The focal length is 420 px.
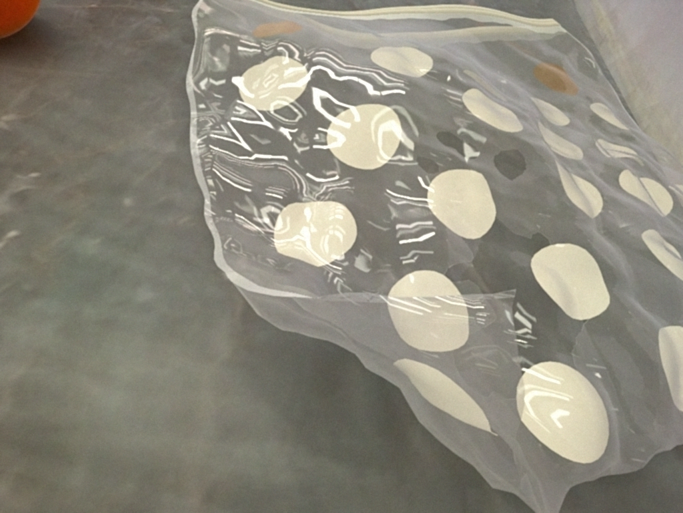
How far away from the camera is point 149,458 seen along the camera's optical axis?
0.11 metres

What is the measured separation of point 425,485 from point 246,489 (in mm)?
49

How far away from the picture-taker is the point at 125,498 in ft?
0.34

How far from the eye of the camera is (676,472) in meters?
0.13

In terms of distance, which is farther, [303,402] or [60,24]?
[60,24]

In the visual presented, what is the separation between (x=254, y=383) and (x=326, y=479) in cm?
3.5

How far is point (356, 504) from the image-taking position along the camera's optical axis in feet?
0.37

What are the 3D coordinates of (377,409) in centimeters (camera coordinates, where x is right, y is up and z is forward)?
(1.1, -4.7, 12.9)

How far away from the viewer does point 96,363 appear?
12.3cm

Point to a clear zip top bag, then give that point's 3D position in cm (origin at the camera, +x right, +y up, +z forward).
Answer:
(521, 350), at (5.6, -2.9, 13.1)

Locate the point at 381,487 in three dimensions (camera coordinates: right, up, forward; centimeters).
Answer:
(1.1, -6.4, 11.5)

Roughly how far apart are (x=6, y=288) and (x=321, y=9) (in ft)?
0.99

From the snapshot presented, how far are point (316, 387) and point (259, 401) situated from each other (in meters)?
0.02

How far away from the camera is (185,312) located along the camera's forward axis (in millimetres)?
139

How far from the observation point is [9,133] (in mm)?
179

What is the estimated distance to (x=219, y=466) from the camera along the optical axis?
11.2cm

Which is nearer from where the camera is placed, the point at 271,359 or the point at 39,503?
the point at 39,503

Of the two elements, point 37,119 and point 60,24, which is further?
point 60,24
